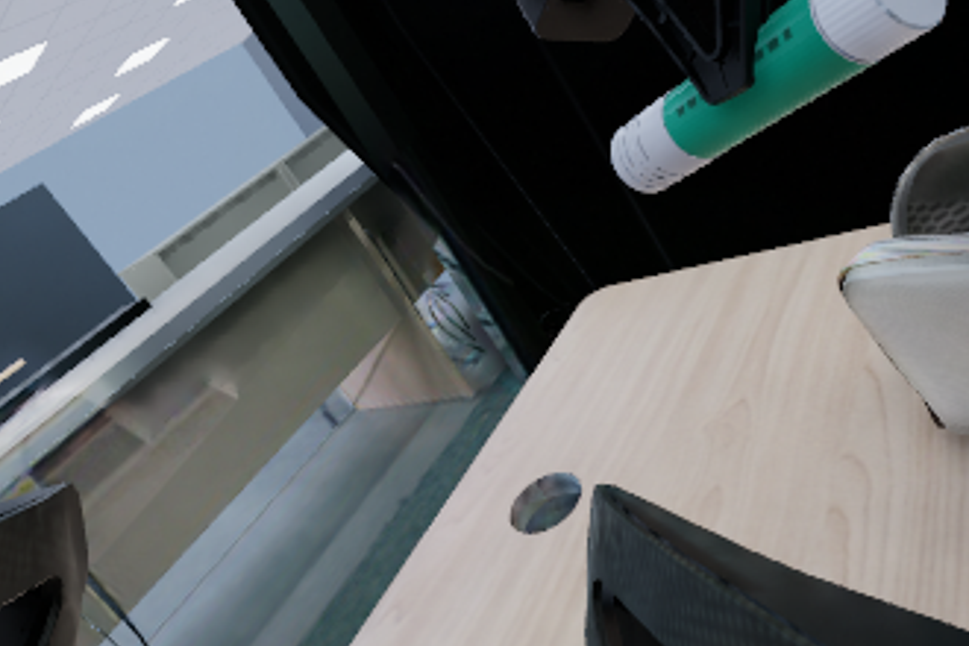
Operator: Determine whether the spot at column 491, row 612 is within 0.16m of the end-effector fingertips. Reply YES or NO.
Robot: NO
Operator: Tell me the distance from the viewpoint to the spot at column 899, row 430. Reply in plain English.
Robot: Estimated at 0.339m.
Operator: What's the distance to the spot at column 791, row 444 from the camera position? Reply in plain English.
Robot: 0.370m, roughly.
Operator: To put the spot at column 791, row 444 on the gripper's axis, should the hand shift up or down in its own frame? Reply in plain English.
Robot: It's down.
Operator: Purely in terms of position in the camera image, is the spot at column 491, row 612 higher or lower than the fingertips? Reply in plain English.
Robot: In the camera image, the spot at column 491, row 612 appears lower than the fingertips.
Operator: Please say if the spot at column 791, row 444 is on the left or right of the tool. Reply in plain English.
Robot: Hmm, right.
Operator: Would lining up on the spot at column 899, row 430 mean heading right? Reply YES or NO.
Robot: YES
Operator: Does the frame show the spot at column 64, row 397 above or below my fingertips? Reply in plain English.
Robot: The spot at column 64, row 397 appears above the fingertips in the frame.
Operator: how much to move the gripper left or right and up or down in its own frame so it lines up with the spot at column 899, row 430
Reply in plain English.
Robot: Move the gripper 0.242m right and 0.106m down.
